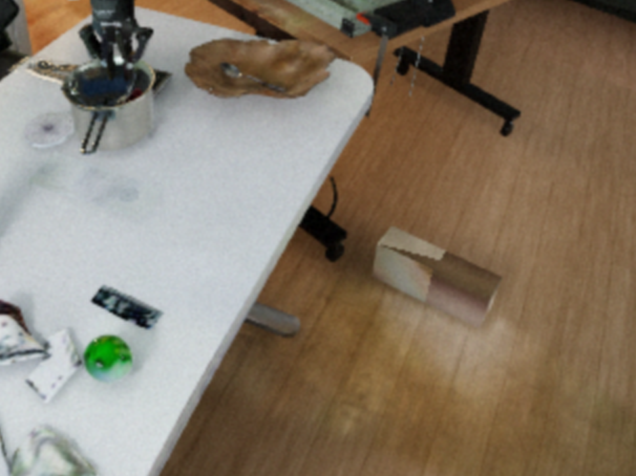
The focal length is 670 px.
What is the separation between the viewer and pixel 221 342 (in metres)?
0.91

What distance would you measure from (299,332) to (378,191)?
649 mm

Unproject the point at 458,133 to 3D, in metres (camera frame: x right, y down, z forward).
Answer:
(0.544, -0.410, 2.525)

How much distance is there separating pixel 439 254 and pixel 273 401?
24.49 inches

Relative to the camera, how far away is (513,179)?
2.35 m

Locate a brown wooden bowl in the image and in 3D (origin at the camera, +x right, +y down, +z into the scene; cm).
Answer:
[267, 68], at (-11.3, -35.5, 137.5)

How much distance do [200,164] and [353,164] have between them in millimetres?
1232

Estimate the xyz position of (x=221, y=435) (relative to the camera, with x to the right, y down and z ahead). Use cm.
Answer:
(-25.1, 48.4, 160.0)

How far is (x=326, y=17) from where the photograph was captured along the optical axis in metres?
1.53

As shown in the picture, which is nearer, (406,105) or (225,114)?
(225,114)

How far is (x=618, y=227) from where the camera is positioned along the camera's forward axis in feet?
7.20

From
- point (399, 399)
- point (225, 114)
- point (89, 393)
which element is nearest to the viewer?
point (89, 393)

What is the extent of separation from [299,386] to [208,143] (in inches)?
29.93

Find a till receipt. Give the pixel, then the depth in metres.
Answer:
(124,198), 1.098 metres

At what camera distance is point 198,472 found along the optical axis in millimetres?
1525

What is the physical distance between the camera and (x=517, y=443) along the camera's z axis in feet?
5.26

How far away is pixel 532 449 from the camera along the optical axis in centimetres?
159.0

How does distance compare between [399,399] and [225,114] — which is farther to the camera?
[399,399]

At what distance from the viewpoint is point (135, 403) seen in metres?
0.84
